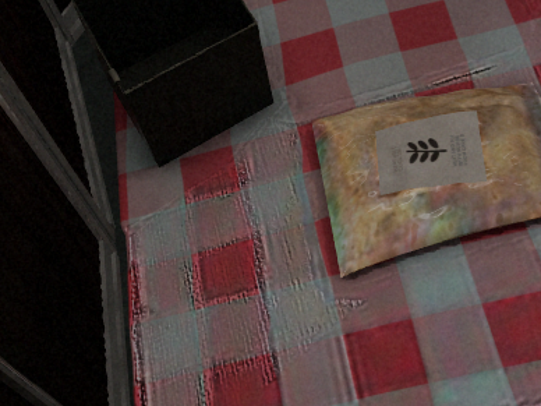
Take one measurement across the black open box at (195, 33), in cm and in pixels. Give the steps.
Real span ≈ 10.6 cm
Edges: (110, 82), (246, 5)
Span in the image = √((246 − 110)² + (82 − 5)²) = 156 px
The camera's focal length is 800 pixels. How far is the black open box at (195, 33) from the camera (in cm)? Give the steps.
Distance from the camera = focal length × real span ÷ span in the image = 800 × 10.6 ÷ 156 = 54.4 cm
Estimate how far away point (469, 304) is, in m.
0.473
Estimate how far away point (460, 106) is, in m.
0.514
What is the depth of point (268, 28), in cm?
62.1
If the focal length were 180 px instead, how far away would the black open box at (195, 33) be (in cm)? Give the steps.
Distance from the camera = focal length × real span ÷ span in the image = 180 × 10.6 ÷ 156 = 12.2 cm
